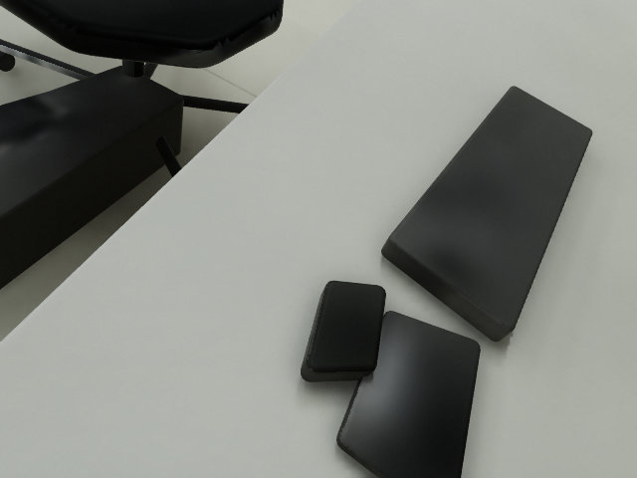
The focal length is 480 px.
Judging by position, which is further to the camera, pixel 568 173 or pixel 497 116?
pixel 497 116

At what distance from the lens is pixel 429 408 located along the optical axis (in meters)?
0.194

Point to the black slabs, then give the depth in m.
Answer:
(432,405), 0.196 m

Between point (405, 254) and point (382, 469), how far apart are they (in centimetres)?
9.9

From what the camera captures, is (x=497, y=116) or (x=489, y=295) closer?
(x=489, y=295)

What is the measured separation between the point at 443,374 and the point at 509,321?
4.4 centimetres

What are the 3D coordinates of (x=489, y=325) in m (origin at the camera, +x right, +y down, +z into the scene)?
(0.080, 0.040, 0.226)

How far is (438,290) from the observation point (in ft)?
0.767

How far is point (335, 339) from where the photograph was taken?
7.71 inches

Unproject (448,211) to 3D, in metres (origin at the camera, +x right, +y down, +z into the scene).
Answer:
(0.070, -0.015, 0.259)

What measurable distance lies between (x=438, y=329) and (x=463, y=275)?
0.031 m

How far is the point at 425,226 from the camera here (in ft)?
0.813

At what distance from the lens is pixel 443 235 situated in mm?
247

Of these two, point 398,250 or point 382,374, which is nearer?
point 382,374

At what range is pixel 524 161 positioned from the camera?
1.012ft

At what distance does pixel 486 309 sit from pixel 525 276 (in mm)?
36

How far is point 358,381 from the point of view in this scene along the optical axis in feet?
0.641

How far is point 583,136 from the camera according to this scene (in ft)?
1.144
